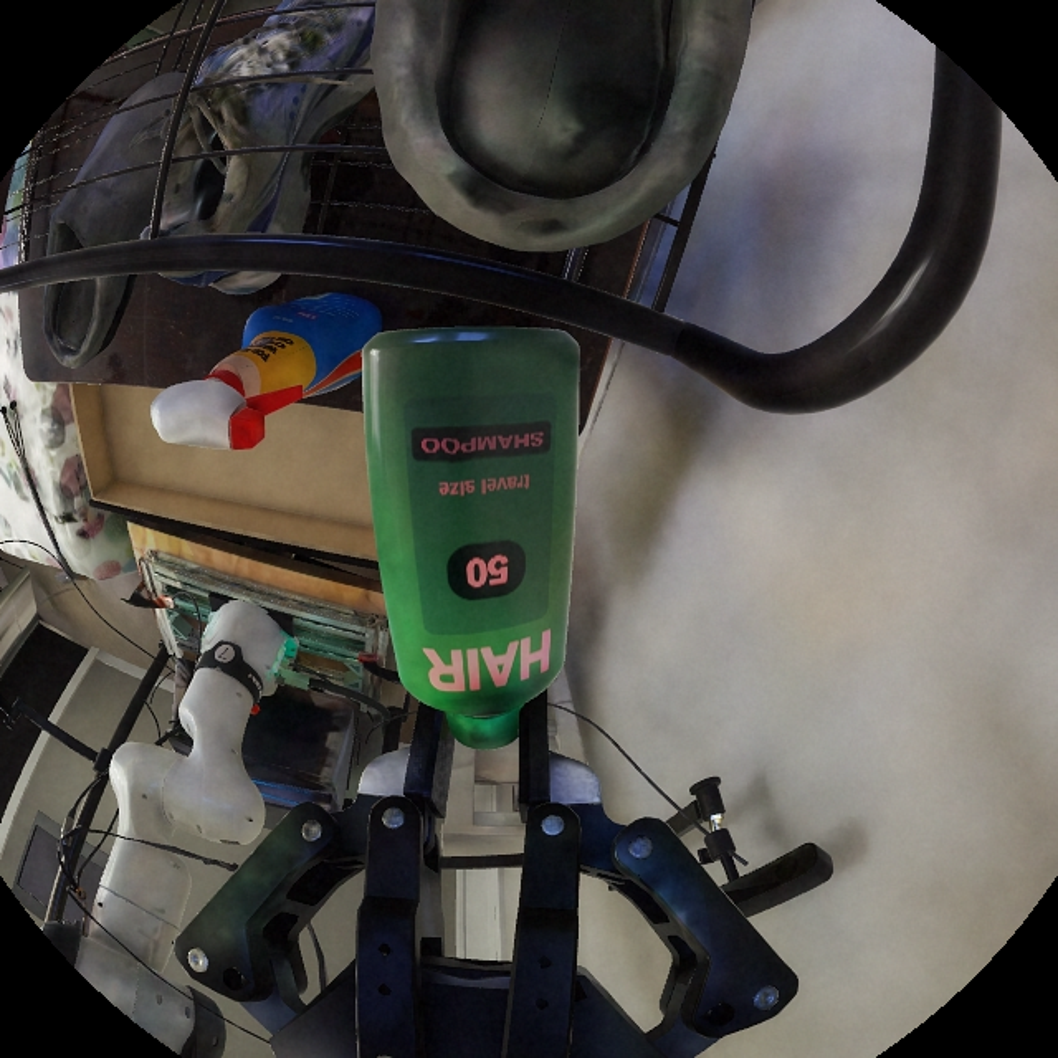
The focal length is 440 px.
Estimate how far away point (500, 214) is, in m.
0.080
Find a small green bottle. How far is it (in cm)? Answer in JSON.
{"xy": [450, 543], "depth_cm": 7.6}
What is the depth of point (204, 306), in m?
0.353
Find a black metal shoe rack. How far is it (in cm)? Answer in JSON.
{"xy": [936, 276], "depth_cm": 3.7}
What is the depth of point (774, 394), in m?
0.078
